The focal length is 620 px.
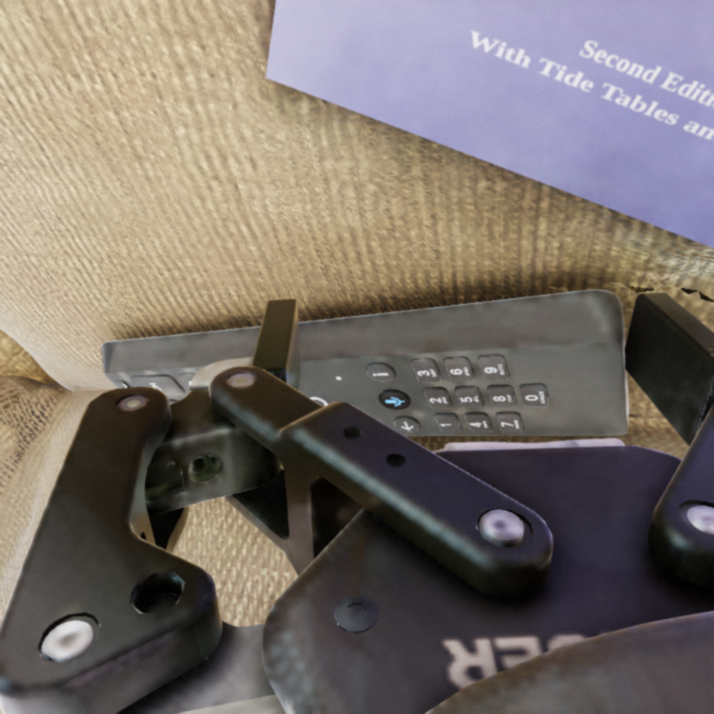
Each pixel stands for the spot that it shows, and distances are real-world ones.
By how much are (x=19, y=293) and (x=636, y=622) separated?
0.239 m

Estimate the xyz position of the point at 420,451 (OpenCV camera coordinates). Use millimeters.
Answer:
(9, 13, 88)

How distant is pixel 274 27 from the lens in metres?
0.116

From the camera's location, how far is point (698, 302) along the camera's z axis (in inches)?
6.96

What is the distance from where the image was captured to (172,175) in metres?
0.162

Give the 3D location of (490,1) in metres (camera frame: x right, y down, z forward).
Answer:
(0.023, -0.060, 0.104)

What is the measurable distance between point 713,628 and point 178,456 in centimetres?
8.8

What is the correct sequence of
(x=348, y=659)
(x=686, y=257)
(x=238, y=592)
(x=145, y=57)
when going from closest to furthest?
(x=348, y=659) → (x=145, y=57) → (x=686, y=257) → (x=238, y=592)

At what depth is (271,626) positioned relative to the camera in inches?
2.85

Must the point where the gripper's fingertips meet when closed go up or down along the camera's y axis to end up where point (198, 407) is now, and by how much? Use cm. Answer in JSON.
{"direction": "down", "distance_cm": 2.3}

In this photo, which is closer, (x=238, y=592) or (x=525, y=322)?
(x=525, y=322)

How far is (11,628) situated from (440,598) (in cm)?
4.8

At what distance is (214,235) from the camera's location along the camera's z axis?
0.178 meters

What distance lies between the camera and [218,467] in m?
0.114

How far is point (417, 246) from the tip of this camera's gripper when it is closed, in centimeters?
2.0

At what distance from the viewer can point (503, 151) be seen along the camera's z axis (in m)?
0.125

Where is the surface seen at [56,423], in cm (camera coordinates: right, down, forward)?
(-15.1, 3.3, 30.9)

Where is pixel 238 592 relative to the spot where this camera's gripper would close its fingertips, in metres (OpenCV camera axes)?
(-0.063, 0.085, 0.017)

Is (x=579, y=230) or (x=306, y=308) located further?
(x=306, y=308)

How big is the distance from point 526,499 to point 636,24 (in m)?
0.079

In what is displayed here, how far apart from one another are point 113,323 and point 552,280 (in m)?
0.157

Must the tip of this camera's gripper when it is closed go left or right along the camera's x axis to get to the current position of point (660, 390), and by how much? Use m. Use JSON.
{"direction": "right", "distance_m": 0.044}

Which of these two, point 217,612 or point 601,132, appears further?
point 601,132

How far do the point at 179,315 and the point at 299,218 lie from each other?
7.1cm

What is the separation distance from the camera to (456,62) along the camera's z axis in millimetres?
114

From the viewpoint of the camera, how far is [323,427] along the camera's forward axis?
0.094 metres

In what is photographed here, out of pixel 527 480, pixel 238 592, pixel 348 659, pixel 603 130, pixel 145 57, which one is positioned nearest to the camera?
pixel 348 659
